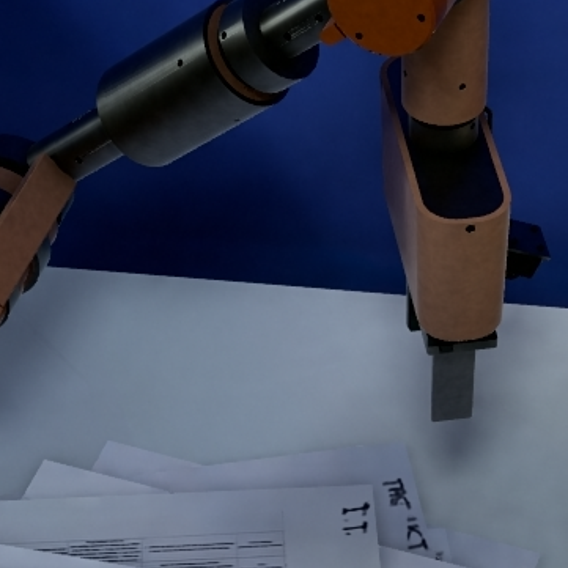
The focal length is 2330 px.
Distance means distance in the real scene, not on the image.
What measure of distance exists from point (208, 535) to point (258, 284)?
24.0 centimetres

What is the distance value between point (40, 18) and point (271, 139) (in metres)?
0.168

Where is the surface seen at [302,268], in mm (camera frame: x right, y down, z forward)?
(13, -11, 1590)

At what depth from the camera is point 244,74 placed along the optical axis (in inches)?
45.63

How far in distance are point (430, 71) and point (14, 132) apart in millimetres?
451

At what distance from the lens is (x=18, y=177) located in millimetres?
1281

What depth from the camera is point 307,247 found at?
1.576 m

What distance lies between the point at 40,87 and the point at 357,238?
0.770ft

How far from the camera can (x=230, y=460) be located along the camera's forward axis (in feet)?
4.726

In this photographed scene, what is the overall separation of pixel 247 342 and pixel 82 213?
0.506 ft

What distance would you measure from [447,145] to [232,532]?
305 millimetres

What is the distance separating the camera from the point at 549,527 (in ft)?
4.582

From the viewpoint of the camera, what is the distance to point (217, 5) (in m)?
1.178

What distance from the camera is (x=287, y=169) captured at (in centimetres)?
152.7

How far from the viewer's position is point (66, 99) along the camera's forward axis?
59.39 inches

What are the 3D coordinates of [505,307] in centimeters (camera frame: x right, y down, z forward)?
(14.6, 1.6, 153.9)

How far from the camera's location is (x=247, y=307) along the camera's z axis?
5.058 ft

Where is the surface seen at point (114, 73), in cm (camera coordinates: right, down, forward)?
(-8.8, -11.0, 122.0)
